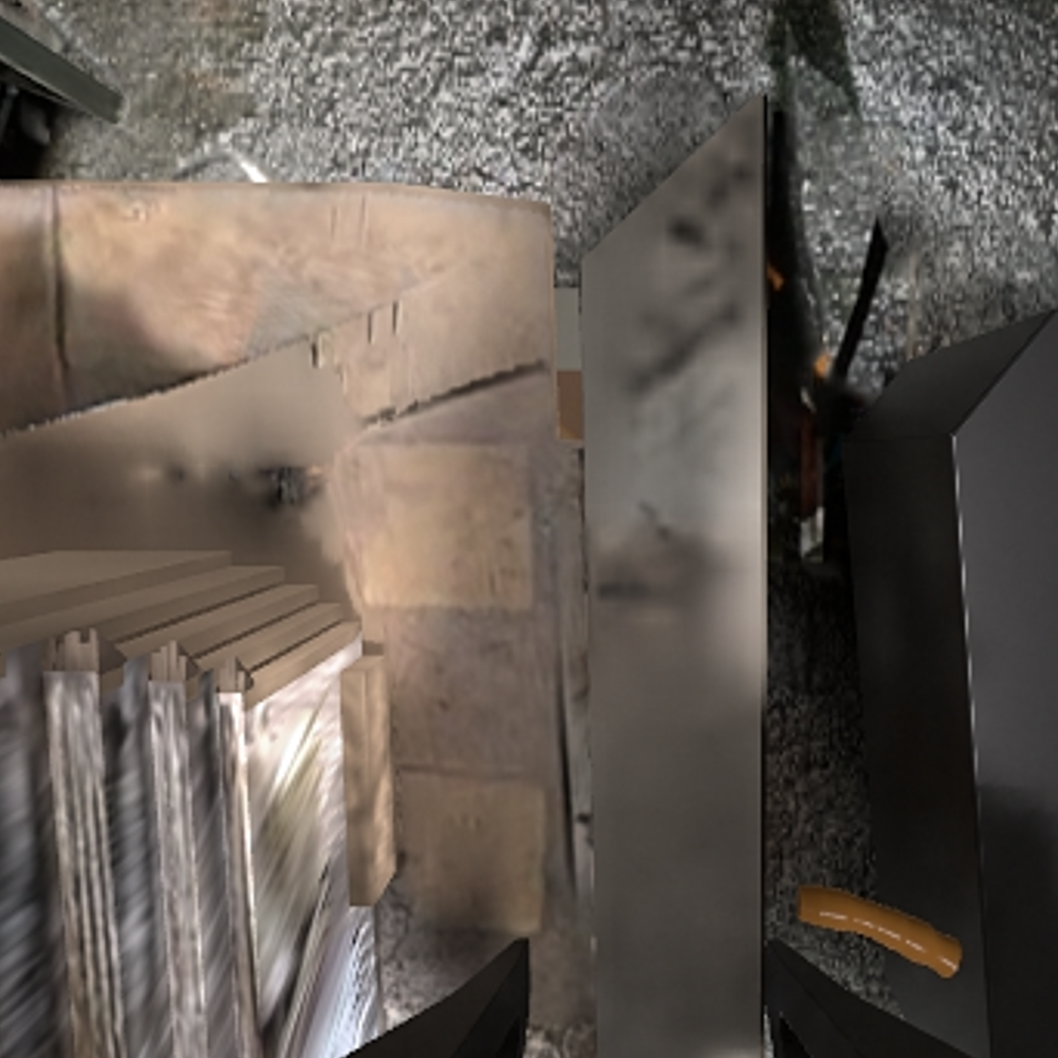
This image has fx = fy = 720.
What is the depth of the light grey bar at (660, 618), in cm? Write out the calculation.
Physical span ≈ 3.4 cm
Opposite edges: (588, 618), (760, 618)
Span in the image = 760 - 588 = 172 px
Depth = focal length × physical span / span in the image = 720 × 3.4 / 172 = 14.2 cm
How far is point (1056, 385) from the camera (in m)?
0.392
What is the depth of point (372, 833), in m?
0.144
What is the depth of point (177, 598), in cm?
11.5
